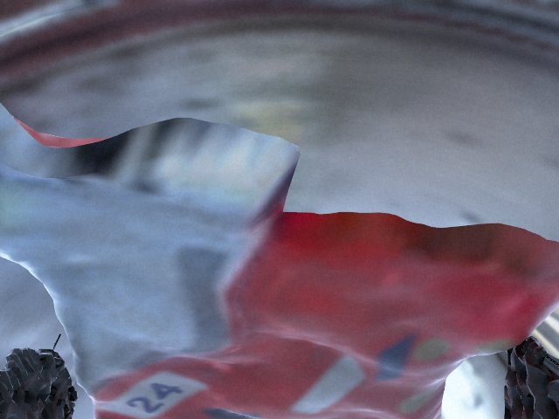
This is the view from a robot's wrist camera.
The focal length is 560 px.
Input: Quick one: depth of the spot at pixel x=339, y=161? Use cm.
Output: 12.4
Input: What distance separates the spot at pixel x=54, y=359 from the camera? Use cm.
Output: 9.1
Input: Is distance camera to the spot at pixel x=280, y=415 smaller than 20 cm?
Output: yes
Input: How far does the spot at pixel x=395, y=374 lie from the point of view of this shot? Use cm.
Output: 9.6
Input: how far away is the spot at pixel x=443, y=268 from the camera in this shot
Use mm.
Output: 72
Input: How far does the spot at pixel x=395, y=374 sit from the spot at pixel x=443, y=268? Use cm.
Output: 3.1
